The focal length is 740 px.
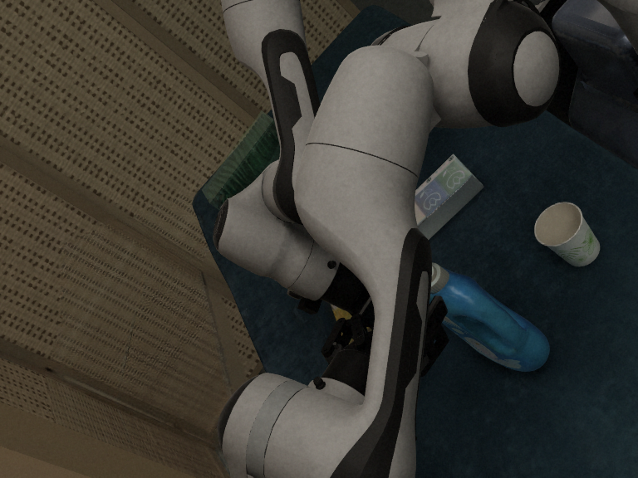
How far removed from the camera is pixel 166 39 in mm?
2140

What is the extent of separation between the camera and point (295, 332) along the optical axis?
1.429 metres

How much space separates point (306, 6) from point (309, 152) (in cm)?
179.7

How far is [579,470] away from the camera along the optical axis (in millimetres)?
933

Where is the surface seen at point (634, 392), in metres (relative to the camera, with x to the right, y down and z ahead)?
(0.400, 0.194, 0.936)

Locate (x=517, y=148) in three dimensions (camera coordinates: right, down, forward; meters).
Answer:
(0.344, -0.158, 1.280)

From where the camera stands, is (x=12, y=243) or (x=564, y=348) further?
(x=12, y=243)

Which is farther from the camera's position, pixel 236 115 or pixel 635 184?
pixel 236 115

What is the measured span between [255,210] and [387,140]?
0.411 meters

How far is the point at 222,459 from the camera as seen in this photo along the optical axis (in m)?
2.486

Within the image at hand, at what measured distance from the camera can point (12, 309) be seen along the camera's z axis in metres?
2.061

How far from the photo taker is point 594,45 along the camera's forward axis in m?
1.262

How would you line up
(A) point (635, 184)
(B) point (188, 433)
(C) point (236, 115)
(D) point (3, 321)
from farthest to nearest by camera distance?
(B) point (188, 433) > (C) point (236, 115) > (D) point (3, 321) > (A) point (635, 184)

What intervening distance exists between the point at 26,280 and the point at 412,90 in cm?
169.2

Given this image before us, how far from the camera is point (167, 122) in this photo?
86.88 inches

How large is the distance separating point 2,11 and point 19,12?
0.133 ft

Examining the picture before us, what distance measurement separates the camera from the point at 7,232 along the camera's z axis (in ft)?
6.575
